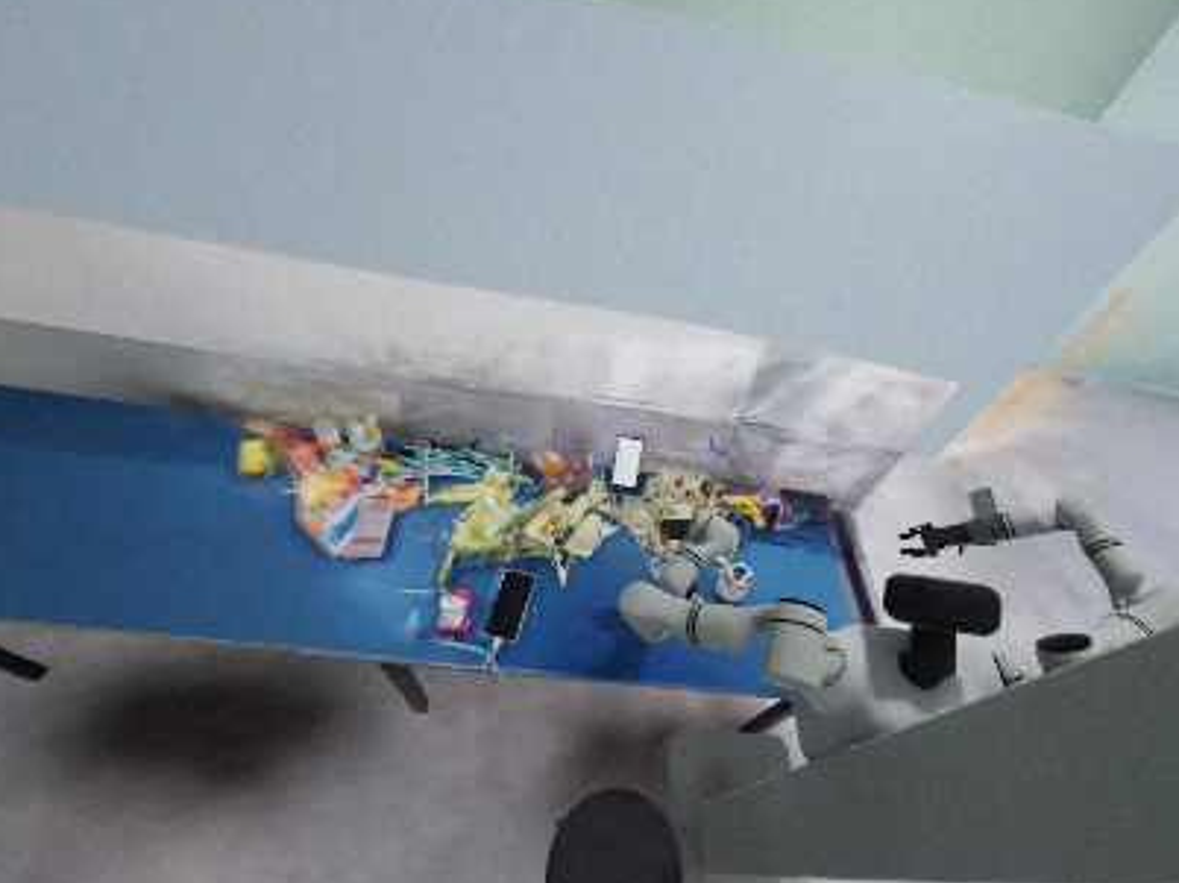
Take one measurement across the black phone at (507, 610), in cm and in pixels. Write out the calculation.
True span ≈ 16.2 cm
Opposite edges: (499, 639), (519, 572)
Apparent span = √((519 − 499)² + (639 − 572)²) = 70 px
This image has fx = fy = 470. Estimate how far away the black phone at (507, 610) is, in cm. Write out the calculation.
Distance = focal length × true span ÷ apparent span = 470 × 16.2 ÷ 70 = 108.8 cm
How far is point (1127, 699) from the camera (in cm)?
37.8
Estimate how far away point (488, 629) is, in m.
1.072
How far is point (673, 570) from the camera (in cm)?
85.1
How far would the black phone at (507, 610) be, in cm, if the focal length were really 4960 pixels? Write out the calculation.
Distance = focal length × true span ÷ apparent span = 4960 × 16.2 ÷ 70 = 1147.9 cm
